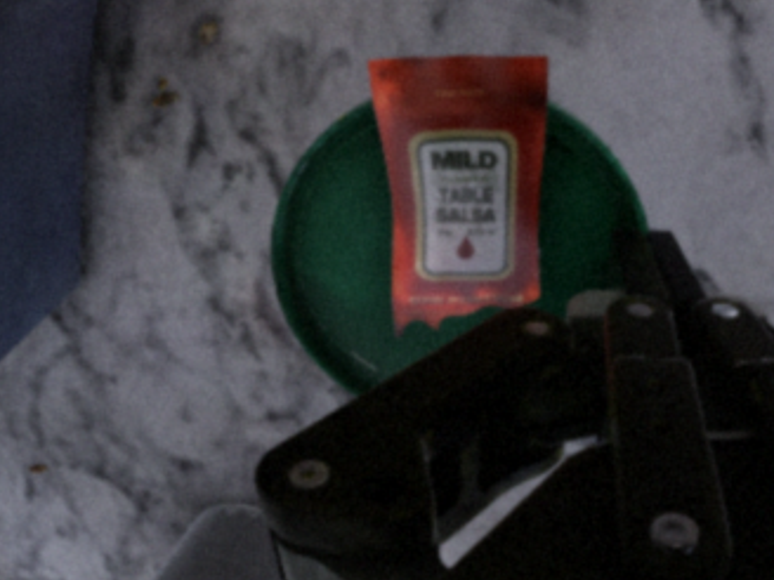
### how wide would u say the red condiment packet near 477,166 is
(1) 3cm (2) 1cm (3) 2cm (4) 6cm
(1) 3cm

